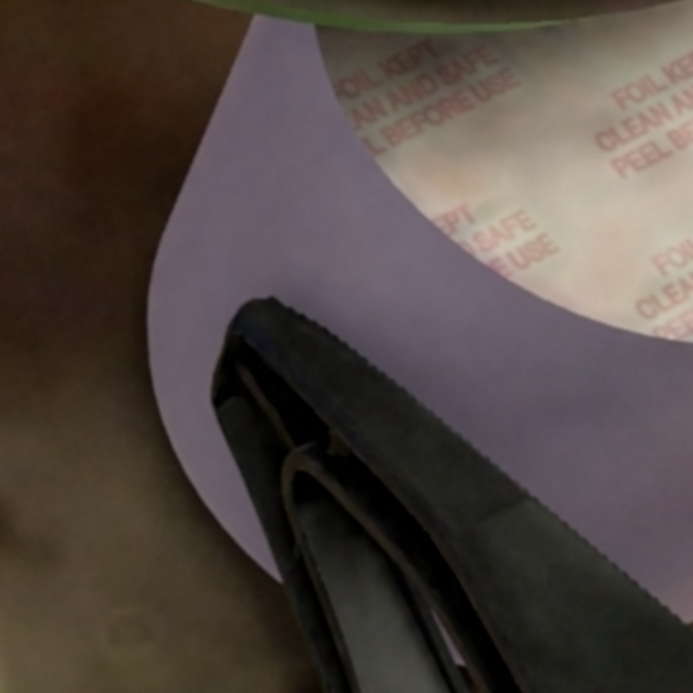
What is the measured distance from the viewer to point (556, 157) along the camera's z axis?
1.252 feet

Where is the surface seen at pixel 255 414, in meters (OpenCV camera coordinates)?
(-0.008, 0.006, 0.401)

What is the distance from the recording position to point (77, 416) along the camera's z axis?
432 mm

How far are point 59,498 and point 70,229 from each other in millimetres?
30

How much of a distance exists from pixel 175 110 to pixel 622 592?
10.8 centimetres

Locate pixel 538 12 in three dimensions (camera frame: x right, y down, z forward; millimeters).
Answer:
(15, -26, 360)

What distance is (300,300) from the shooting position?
0.393 metres

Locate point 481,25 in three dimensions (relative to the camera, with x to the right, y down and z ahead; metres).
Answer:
(0.011, -0.025, 0.369)

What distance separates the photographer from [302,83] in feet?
1.263

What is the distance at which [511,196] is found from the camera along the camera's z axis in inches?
14.90

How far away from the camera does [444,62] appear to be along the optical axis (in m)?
0.384

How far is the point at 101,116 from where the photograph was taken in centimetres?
45.1

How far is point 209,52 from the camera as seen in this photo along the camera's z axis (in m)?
0.458

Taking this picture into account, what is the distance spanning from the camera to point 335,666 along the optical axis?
1.303 ft
